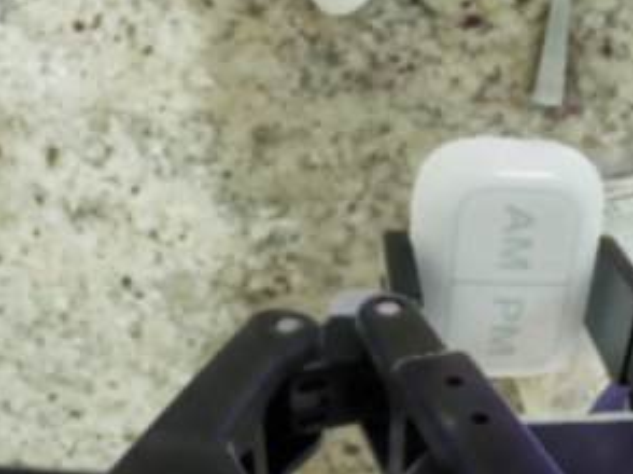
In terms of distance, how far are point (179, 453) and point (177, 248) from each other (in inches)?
11.57

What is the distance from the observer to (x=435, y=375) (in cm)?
9.5

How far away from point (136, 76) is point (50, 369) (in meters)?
0.198

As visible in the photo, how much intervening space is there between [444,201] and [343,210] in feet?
0.720

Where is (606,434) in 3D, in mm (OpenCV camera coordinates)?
(42, 29, 90)

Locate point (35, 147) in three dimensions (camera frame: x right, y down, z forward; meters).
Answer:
(-0.156, -0.050, 0.355)

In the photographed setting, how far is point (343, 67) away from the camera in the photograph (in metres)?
0.332

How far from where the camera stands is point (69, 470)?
17.60 inches

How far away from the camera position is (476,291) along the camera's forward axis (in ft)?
0.487

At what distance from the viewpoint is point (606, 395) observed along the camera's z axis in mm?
219

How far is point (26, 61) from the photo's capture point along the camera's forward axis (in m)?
0.336

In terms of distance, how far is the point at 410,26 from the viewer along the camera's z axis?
1.056ft

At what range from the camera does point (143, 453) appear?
0.286 feet

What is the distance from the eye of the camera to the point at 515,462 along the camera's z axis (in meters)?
0.078

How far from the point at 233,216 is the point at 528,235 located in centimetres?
24.1

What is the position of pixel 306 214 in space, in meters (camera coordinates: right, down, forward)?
(-0.005, -0.012, 0.363)
